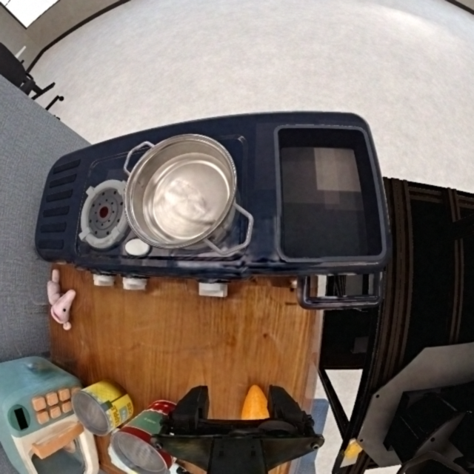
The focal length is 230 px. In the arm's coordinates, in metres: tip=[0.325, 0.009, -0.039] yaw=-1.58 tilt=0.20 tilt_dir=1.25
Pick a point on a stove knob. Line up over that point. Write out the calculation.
Stove knob: at (203, 290)
Going straight down, the gripper lands at: (249, 370)
Error right in the image ≈ -0.043 m
Error up in the image ≈ 0.088 m
Image right, in the arm's axes = (cos(yaw), sin(yaw)) = (cos(-1.58), sin(-1.58)) = (-0.009, -1.000)
Image up, in the arm's axes = (-sin(yaw), cos(yaw)) = (1.000, -0.009)
Move = error right × image right + error up × image up = -0.043 × (-0.009, -1.000) + 0.088 × (1.000, -0.009) = (0.088, 0.042) m
New position = tip + move = (0.325, 0.009) + (0.088, 0.042) = (0.413, 0.051) m
Distance to move = √(0.088² + 0.042²) = 0.098 m
Lined up before the move (within 0.02 m)? 0.098 ≥ 0.02, so no
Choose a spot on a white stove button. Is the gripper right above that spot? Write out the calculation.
White stove button: at (135, 247)
Going straight down, the gripper lands at: (249, 370)
Error right in the image ≈ -0.109 m
Error up in the image ≈ 0.128 m
Image right, in the arm's axes = (cos(yaw), sin(yaw)) = (cos(-1.58), sin(-1.58)) = (-0.009, -1.000)
Image up, in the arm's axes = (-sin(yaw), cos(yaw)) = (1.000, -0.009)
Move = error right × image right + error up × image up = -0.109 × (-0.009, -1.000) + 0.128 × (1.000, -0.009) = (0.129, 0.108) m
New position = tip + move = (0.325, 0.009) + (0.129, 0.108) = (0.454, 0.117) m
Distance to move = √(0.129² + 0.108²) = 0.168 m
Lined up (within 0.02 m)? 0.168 ≥ 0.02, so no
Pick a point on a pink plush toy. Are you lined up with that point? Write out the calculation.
Pink plush toy: at (63, 303)
Going straight down, the gripper lands at: (249, 370)
Error right in the image ≈ -0.263 m
Error up in the image ≈ 0.053 m
Image right, in the arm's axes = (cos(yaw), sin(yaw)) = (cos(-1.58), sin(-1.58)) = (-0.009, -1.000)
Image up, in the arm's axes = (-sin(yaw), cos(yaw)) = (1.000, -0.009)
Move = error right × image right + error up × image up = -0.263 × (-0.009, -1.000) + 0.053 × (1.000, -0.009) = (0.055, 0.263) m
New position = tip + move = (0.325, 0.009) + (0.055, 0.263) = (0.380, 0.272) m
Distance to move = √(0.055² + 0.263²) = 0.269 m
Lined up (within 0.02 m)? 0.269 ≥ 0.02, so no
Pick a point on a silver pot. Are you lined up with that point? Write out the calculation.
Silver pot: at (173, 178)
Going straight down, the gripper lands at: (249, 370)
Error right in the image ≈ -0.066 m
Error up in the image ≈ 0.192 m
Image right, in the arm's axes = (cos(yaw), sin(yaw)) = (cos(-1.58), sin(-1.58)) = (-0.009, -1.000)
Image up, in the arm's axes = (-sin(yaw), cos(yaw)) = (1.000, -0.009)
Move = error right × image right + error up × image up = -0.066 × (-0.009, -1.000) + 0.192 × (1.000, -0.009) = (0.193, 0.064) m
New position = tip + move = (0.325, 0.009) + (0.193, 0.064) = (0.518, 0.073) m
Distance to move = √(0.193² + 0.064²) = 0.203 m
Lined up (within 0.02 m)? 0.203 ≥ 0.02, so no
